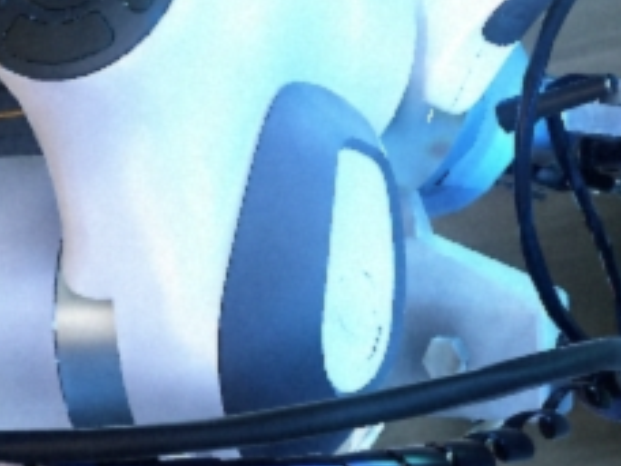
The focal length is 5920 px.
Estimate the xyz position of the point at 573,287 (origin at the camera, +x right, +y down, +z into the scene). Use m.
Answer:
(0.091, 0.019, 2.059)

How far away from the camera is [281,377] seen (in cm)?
159.6

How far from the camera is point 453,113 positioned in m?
1.711

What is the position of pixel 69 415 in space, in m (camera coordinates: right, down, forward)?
(-0.066, 0.050, 1.615)

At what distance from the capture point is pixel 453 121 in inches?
67.56

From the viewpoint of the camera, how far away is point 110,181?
5.218 ft

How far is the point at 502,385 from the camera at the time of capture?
5.204ft

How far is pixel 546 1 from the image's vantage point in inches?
67.36

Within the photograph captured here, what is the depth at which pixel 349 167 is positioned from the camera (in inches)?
63.83

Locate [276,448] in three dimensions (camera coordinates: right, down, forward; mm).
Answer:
(-9, 58, 1609)

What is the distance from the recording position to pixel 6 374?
63.63 inches

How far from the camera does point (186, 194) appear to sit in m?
1.590
